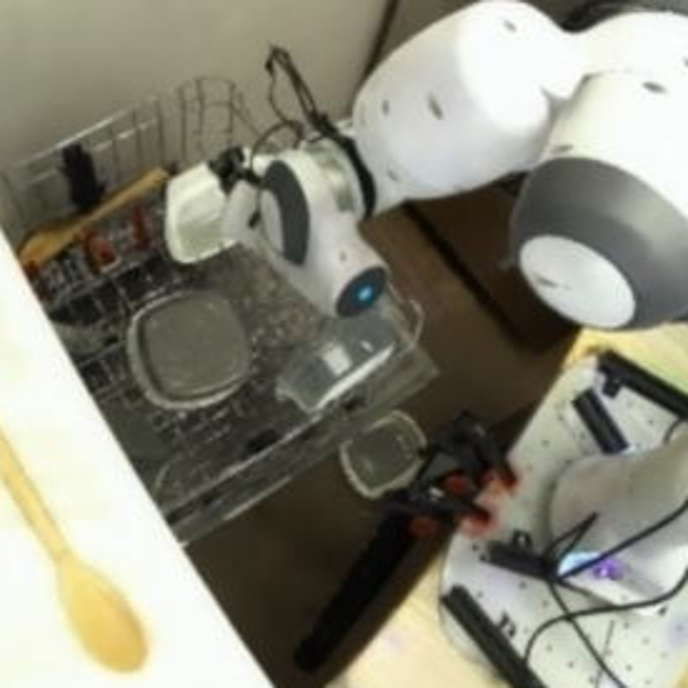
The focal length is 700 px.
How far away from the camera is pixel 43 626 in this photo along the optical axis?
20.76 inches

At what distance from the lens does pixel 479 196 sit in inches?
59.50

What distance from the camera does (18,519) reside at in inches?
21.63

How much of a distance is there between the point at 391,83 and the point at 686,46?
18.6 cm

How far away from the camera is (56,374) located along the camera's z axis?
0.596m

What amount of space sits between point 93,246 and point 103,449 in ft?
1.535

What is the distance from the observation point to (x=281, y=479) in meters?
1.352

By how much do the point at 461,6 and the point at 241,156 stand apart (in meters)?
0.638

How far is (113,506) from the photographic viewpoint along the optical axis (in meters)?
0.574

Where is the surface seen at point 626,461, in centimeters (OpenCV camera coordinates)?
(30.8, 13.7, 72.6)

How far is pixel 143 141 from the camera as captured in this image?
4.086ft

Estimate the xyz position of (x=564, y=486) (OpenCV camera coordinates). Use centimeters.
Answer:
(26.4, 17.5, 80.8)

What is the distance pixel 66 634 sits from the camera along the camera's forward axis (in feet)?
1.741

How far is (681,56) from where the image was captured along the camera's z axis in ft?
1.087

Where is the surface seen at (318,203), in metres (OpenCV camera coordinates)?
(-0.023, -0.132, 0.657)
